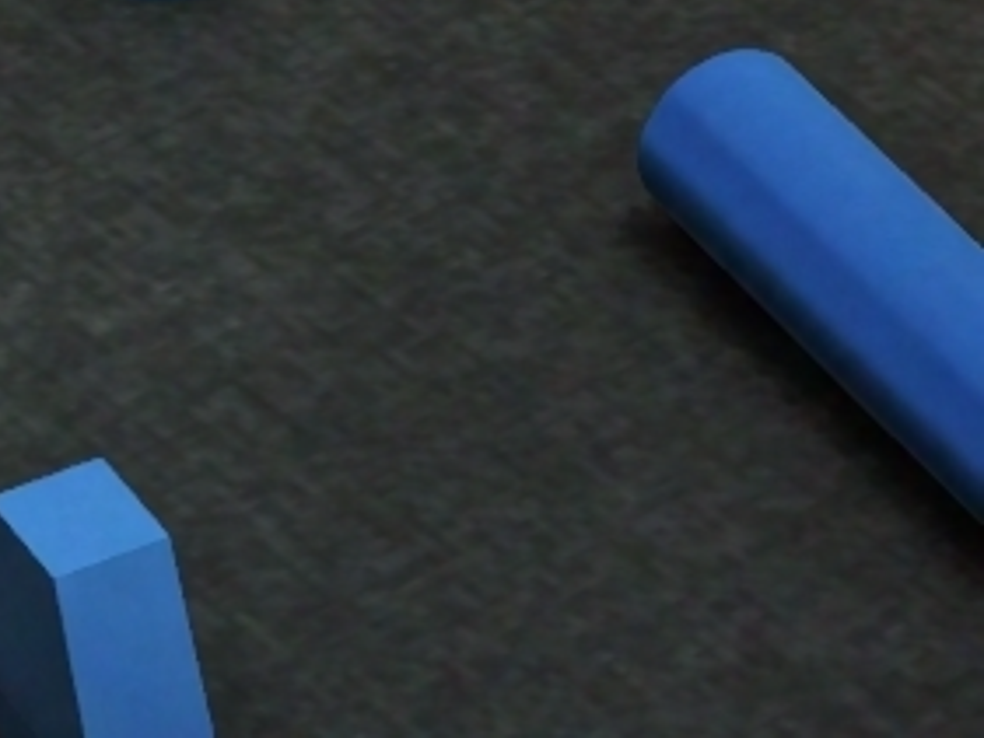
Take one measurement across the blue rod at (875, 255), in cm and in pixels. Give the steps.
Actual span ≈ 1.4 cm
Endpoints: (795, 337), (931, 199)
Apparent span = √((931 - 795)² + (337 - 199)²) = 194 px
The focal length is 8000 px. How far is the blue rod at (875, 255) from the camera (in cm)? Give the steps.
Depth = focal length × actual span / apparent span = 8000 × 1.4 / 194 = 57.7 cm
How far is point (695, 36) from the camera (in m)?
0.637
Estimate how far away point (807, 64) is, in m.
0.633
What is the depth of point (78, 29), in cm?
64.0
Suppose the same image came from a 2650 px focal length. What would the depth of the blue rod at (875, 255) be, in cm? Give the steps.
Depth = focal length × actual span / apparent span = 2650 × 1.4 / 194 = 19.1 cm
